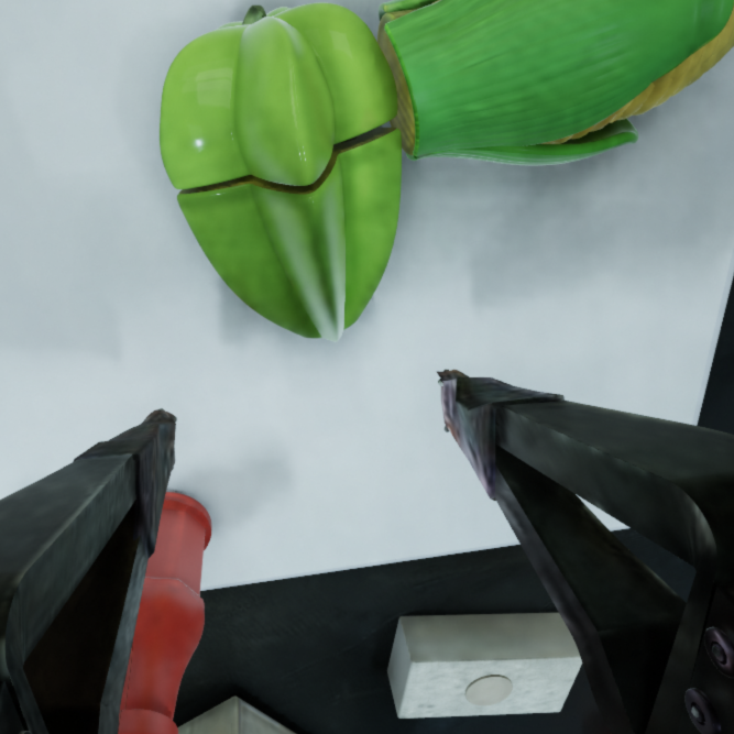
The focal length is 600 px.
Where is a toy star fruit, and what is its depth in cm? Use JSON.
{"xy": [212, 110], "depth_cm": 11.5}
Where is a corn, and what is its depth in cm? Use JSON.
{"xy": [567, 70], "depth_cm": 10.9}
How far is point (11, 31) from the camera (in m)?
0.137
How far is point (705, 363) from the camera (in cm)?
19.4
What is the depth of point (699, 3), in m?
0.104
